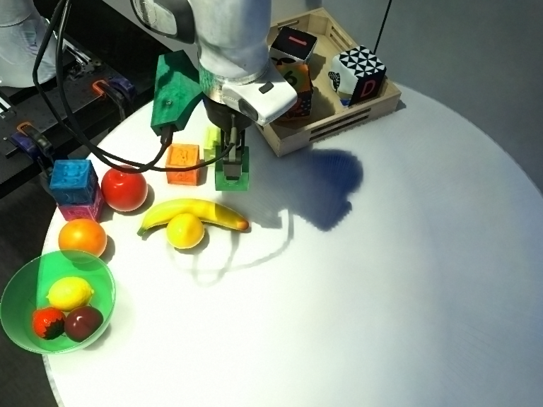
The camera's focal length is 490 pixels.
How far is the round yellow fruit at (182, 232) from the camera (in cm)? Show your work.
Real size ≈ 5.9 cm
Edge pixels: (171, 244), (197, 218)
Size in the image = sqrt((197 - 171)^2 + (244 - 218)^2) = 37 px
Distance = focal length * real size / size in the image = 490 * 5.9 / 37 = 78.1 cm
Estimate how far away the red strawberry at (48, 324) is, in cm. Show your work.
Real size ≈ 4.7 cm
Edge pixels: (47, 339), (50, 306)
Size in the image = sqrt((50 - 47)^2 + (339 - 306)^2) = 33 px
Distance = focal length * real size / size in the image = 490 * 4.7 / 33 = 69.8 cm
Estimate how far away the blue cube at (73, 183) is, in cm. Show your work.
Real size ≈ 7.5 cm
Edge pixels: (73, 159), (73, 206)
Size in the image = 206 - 159 = 47 px
Distance = focal length * real size / size in the image = 490 * 7.5 / 47 = 78.2 cm
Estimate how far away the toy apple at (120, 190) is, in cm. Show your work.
Real size ≈ 7.5 cm
Edge pixels: (101, 187), (146, 195)
Size in the image = sqrt((146 - 101)^2 + (195 - 187)^2) = 46 px
Distance = focal length * real size / size in the image = 490 * 7.5 / 46 = 79.9 cm
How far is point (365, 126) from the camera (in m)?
0.988
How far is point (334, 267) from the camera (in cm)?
81.3
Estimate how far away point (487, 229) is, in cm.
87.4
